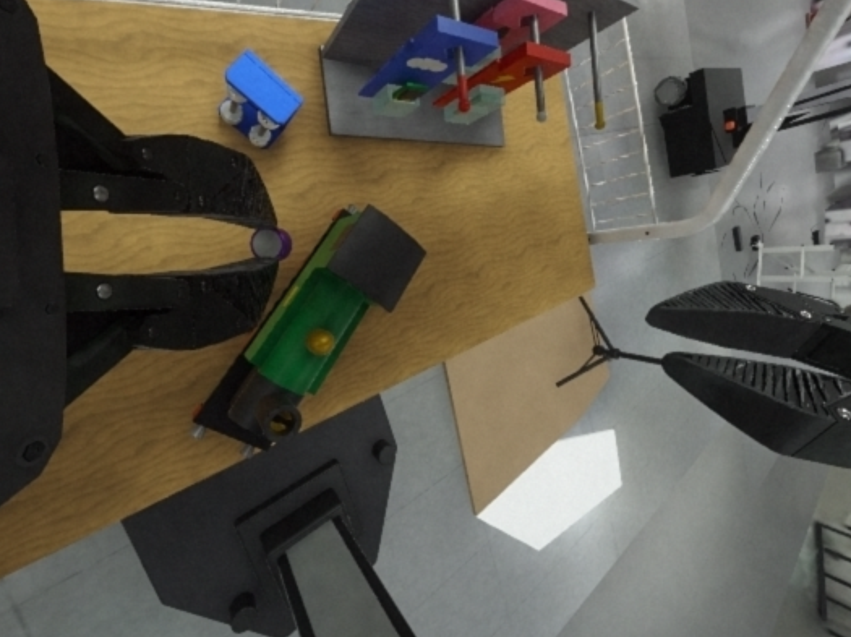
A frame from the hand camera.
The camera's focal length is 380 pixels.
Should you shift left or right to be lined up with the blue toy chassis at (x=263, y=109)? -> left
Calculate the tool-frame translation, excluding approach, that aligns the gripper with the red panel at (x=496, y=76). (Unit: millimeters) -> 125 millimeters right; 113 millimeters up
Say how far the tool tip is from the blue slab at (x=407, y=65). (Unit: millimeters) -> 133 millimeters
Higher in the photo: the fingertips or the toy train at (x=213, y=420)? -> the fingertips
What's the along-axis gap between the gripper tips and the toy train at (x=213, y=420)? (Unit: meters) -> 0.019 meters
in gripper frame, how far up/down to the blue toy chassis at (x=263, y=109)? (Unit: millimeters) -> 78 millimeters up
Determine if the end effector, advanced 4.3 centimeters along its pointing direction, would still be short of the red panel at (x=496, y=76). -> yes
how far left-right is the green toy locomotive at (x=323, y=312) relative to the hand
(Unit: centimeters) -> 2.0 centimeters right
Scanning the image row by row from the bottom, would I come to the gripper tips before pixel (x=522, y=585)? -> no
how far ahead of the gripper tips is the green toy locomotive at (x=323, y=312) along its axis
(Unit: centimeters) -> 2.4 centimeters
